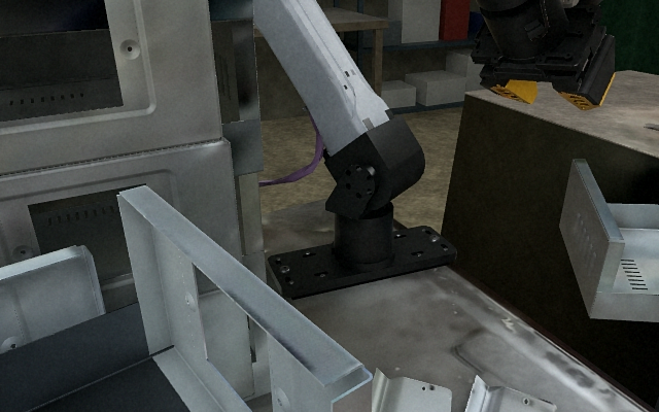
viewer distance to the grey metal casing @ x=591, y=229 ... 52.3 cm
depth of the spot at x=63, y=46 ... 42.5 cm
more distant of the spot at x=8, y=164 / the spot at x=381, y=228 ... The spot at x=381, y=228
nearer to lens (the spot at x=47, y=308 / the spot at x=337, y=254) ... The spot at x=47, y=308
distance from camera to the spot at x=282, y=256 ... 58.1 cm
the spot at x=431, y=256 z-depth ... 57.6 cm
